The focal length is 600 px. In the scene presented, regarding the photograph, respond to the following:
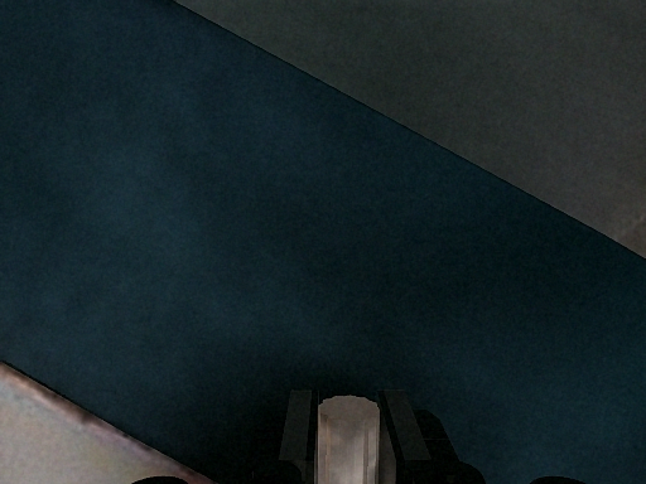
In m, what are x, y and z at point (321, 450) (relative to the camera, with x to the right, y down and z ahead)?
(0.000, 0.048, 0.137)

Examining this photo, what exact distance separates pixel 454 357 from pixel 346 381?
0.038 meters

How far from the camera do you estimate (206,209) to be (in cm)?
19.5

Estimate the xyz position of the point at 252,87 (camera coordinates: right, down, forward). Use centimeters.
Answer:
(-2.2, -4.9, 19.0)

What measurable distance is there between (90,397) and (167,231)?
0.209 ft

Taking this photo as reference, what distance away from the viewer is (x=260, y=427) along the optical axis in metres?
0.132

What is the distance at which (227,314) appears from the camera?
0.200 m

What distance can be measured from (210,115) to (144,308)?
6.7 cm

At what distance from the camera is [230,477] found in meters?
0.209

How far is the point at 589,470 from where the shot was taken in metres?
0.209

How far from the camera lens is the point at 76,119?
19.1 centimetres

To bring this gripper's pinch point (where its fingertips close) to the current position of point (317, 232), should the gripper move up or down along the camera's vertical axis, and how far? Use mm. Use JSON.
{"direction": "up", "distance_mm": 50}

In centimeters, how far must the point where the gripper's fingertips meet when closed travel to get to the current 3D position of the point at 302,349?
6.3

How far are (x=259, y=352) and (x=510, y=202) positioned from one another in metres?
0.097

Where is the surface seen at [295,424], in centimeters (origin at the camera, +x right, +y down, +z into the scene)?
(-0.6, 3.8, 12.5)

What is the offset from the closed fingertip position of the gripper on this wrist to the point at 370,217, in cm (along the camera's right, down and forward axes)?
(0.9, -5.5, 5.5)

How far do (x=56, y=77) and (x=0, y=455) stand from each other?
0.129 metres

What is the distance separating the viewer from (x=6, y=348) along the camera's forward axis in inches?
7.93

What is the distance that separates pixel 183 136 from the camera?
0.192 m

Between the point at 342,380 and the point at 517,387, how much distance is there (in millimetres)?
60

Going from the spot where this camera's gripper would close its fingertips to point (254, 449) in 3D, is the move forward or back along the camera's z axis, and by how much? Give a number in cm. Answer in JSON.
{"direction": "back", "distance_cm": 1.9}

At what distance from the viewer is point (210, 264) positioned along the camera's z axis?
198 millimetres
